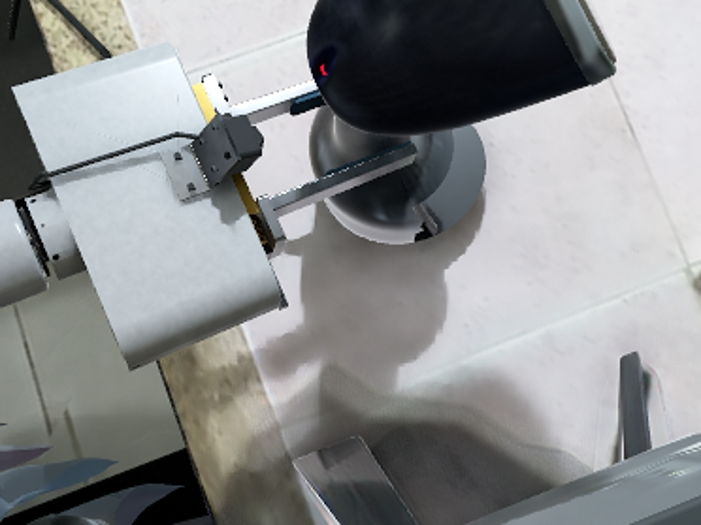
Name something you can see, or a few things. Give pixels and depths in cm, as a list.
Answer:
- black cord (16, 14): 87.1 cm

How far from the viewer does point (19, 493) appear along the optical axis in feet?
3.667

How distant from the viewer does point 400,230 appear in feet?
2.341

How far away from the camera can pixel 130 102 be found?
0.605 metres

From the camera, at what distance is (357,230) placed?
750 millimetres

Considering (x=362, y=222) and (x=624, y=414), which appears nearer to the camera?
(x=362, y=222)

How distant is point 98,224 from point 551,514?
288mm

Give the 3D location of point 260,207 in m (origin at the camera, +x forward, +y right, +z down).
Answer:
(0.606, -0.048, -0.029)

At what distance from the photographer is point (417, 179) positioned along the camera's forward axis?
0.683 meters

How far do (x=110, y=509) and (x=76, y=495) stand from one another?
38.2 centimetres

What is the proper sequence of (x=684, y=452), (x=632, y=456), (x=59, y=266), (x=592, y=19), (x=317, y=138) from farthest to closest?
1. (x=632, y=456)
2. (x=317, y=138)
3. (x=684, y=452)
4. (x=59, y=266)
5. (x=592, y=19)

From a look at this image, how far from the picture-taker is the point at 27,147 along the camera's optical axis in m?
1.440

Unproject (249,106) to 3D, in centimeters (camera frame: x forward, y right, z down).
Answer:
(62.9, -5.6, -8.7)

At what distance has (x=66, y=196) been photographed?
0.586m

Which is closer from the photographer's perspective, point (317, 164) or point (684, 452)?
point (684, 452)

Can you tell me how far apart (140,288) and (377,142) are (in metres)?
0.156

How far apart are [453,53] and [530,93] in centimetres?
4.0

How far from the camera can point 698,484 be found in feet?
1.687
